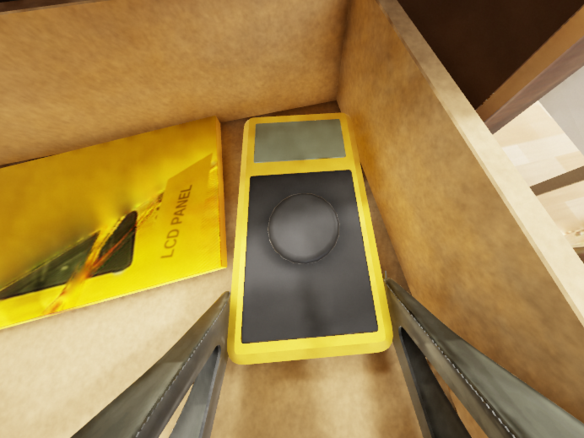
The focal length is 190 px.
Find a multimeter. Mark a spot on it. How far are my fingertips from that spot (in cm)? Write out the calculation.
Where the fingertips would meet: at (309, 294), depth ≈ 9.4 cm
Multimeter: at (275, 313), depth ≈ 8.0 cm
Forward = object depth − fingertip depth = 8.0 − 9.4 = -1.4 cm
Right of the fingertips ≈ -1.4 cm
Down from the fingertips ≈ 0.1 cm
Total distance = √(forward² + right² + down²) = √((-1.4)² + (-1.4)² + 0.1²) = 2.0 cm
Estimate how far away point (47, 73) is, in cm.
10.3
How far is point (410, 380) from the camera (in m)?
0.073
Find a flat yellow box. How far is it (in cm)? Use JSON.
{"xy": [134, 184], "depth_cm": 13.0}
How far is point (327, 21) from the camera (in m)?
0.112
